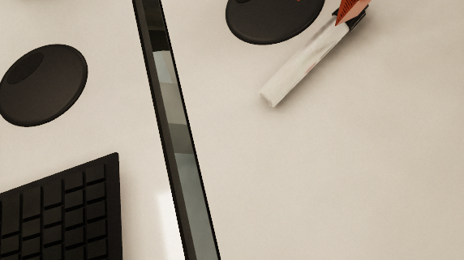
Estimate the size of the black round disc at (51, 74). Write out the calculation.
Actual span ≈ 9.1 cm
Edge pixels: (6, 120), (77, 49)
Span in the image = √((77 − 6)² + (120 − 49)²) = 100 px
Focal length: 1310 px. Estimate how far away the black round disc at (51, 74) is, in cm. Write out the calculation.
Distance = focal length × actual span ÷ span in the image = 1310 × 9.1 ÷ 100 = 119.2 cm
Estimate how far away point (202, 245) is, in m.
1.97
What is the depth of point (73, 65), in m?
1.17
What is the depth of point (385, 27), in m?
1.07
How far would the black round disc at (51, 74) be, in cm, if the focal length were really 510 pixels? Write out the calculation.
Distance = focal length × actual span ÷ span in the image = 510 × 9.1 ÷ 100 = 46.4 cm
